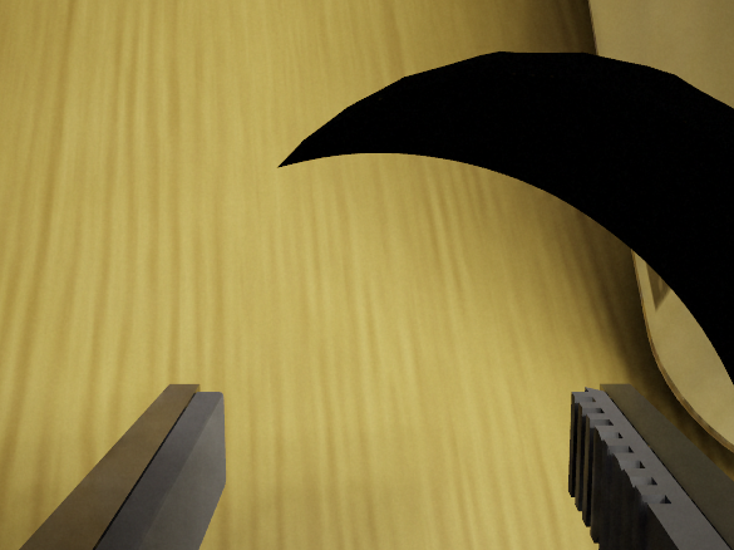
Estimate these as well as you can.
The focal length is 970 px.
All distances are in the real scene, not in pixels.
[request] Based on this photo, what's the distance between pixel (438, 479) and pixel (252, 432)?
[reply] 39 millimeters
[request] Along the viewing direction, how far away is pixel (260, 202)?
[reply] 230 millimeters
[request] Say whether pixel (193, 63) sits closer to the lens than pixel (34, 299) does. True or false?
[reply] False
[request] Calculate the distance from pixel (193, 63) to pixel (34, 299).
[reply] 80 millimeters
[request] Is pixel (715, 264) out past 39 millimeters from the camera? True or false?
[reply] False
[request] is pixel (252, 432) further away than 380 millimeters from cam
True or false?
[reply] False
